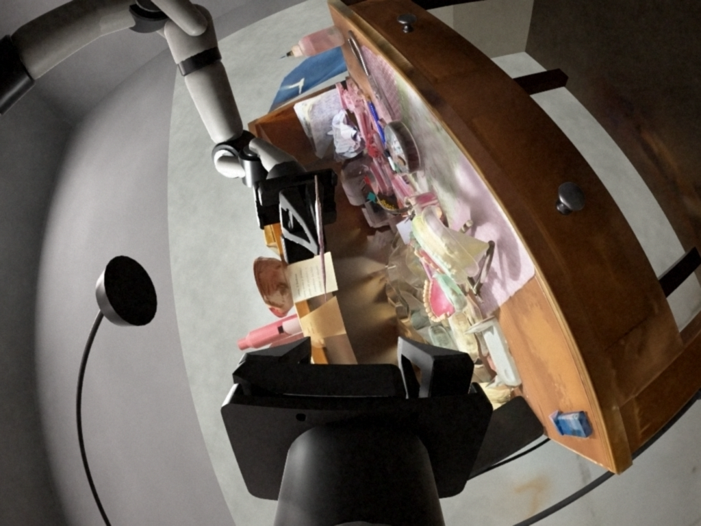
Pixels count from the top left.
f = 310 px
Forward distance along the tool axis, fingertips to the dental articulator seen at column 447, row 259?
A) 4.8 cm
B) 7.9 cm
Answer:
B) 7.9 cm
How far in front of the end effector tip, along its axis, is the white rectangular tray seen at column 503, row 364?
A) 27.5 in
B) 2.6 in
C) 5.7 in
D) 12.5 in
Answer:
C) 5.7 in
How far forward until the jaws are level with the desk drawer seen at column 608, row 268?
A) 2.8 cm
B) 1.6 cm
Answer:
B) 1.6 cm
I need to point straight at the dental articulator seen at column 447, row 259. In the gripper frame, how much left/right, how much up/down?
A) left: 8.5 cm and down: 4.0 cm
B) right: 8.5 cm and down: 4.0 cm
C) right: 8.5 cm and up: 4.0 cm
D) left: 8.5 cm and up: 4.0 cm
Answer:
C) right: 8.5 cm and up: 4.0 cm
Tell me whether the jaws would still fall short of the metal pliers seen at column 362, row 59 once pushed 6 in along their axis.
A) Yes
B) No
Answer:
A) Yes
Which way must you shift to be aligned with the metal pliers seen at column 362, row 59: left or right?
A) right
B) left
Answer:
A) right
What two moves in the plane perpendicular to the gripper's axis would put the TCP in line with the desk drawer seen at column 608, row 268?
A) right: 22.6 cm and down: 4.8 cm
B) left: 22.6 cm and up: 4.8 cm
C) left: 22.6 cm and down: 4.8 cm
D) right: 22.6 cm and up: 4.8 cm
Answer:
D) right: 22.6 cm and up: 4.8 cm
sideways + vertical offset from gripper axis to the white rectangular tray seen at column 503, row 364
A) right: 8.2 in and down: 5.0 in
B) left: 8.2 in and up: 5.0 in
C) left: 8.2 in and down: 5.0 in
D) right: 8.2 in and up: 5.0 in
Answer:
A) right: 8.2 in and down: 5.0 in
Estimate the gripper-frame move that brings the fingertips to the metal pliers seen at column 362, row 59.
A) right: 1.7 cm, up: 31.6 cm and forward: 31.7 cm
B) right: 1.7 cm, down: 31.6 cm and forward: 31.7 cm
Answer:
A) right: 1.7 cm, up: 31.6 cm and forward: 31.7 cm
